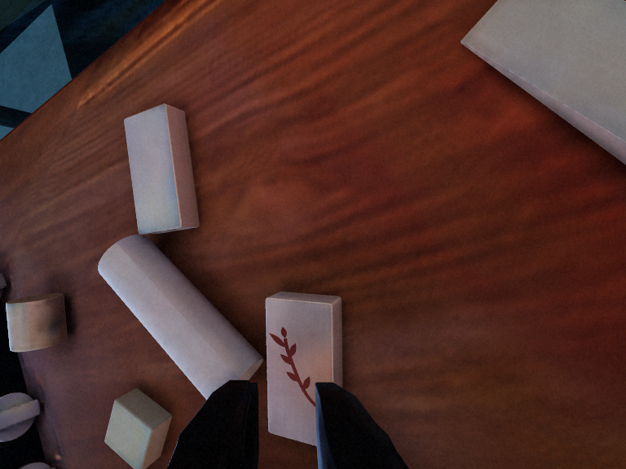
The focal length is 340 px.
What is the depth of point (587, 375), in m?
0.11
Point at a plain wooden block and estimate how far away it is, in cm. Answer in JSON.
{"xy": [140, 415], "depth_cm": 18.6}
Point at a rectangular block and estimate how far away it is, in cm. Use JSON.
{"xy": [152, 142], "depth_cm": 17.1}
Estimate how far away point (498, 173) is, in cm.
12.1
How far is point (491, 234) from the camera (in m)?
0.12
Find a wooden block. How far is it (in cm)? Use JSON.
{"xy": [306, 343], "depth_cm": 14.0}
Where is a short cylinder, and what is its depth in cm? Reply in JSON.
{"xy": [37, 318], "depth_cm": 20.7}
